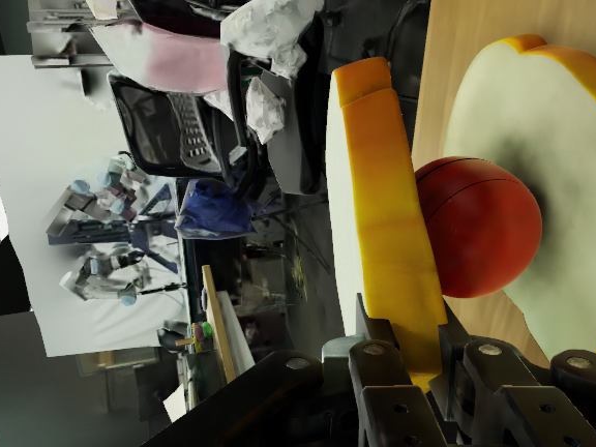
> farther from camera: the surface at (567, 367) than the bread slice near (394, 268)?
no
> Tell me how far it is between the red tomato near (457, 174) and the bread slice near (394, 268). Report lengths in metres. Tell me briefly.
approx 0.068 m
> Where along the depth axis is the red tomato near (457, 174), counting from the camera, in metres? Answer in a sentence.
It's roughly 0.203 m from the lens.
> Where along the depth axis is the surface at (535, 43), counting from the camera, in metres? Answer in a sentence.
It's about 0.220 m away.
> which one is more distant the surface at (476, 400) or the surface at (454, 201)
Answer in a sentence.
The surface at (454, 201) is the more distant one.
> What's farther from the viewpoint: the surface at (492, 397) or the surface at (571, 132)? Tell me briefly.
Farther: the surface at (571, 132)
